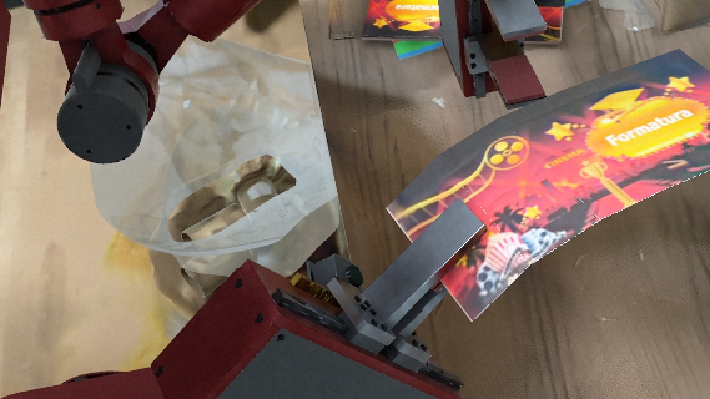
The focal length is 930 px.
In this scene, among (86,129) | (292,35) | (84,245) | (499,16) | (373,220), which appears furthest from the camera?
(292,35)

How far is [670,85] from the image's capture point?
20.06 inches

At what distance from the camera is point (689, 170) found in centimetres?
45.7

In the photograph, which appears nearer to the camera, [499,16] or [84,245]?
[499,16]

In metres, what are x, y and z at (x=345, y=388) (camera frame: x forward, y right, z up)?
(0.464, -0.005, -0.095)

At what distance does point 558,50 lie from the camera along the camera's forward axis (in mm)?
915

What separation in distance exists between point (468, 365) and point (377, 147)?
0.786 feet

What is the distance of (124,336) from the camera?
167.4 centimetres

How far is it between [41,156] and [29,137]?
0.07 meters

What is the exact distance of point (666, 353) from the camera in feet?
2.38

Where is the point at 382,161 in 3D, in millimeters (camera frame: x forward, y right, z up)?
(873, 26, 36)

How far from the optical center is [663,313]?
0.74 m

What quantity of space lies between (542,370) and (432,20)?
392mm

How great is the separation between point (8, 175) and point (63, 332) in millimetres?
422

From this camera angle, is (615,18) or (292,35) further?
(292,35)

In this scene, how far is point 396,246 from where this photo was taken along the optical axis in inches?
32.21

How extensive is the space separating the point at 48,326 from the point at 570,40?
3.865 ft

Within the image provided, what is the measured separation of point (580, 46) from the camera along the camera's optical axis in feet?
3.00

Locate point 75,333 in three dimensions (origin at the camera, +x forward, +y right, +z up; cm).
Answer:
(169.3, -51.0, -24.5)

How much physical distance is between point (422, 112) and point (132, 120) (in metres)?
0.30

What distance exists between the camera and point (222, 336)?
42.9 cm

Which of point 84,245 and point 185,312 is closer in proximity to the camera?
point 185,312

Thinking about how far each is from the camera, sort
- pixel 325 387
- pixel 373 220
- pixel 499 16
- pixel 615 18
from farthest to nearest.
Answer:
pixel 615 18, pixel 373 220, pixel 499 16, pixel 325 387
